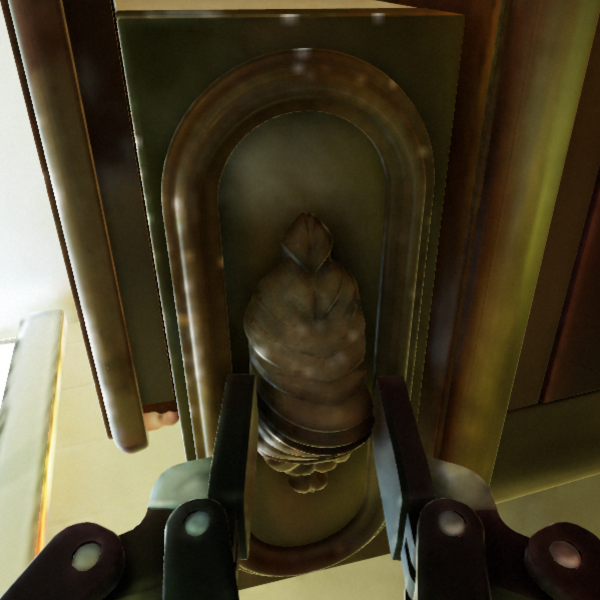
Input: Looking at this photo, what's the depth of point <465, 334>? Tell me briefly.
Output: 174 mm from the camera.
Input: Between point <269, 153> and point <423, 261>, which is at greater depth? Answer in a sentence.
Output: Point <423, 261> sits farther back.
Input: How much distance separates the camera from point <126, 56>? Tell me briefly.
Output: About 106 mm from the camera.
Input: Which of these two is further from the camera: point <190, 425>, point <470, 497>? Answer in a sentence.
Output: It's point <190, 425>.
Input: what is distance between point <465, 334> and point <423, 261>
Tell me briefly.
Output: Approximately 40 mm.
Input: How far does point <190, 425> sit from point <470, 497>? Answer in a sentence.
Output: That's roughly 76 mm.
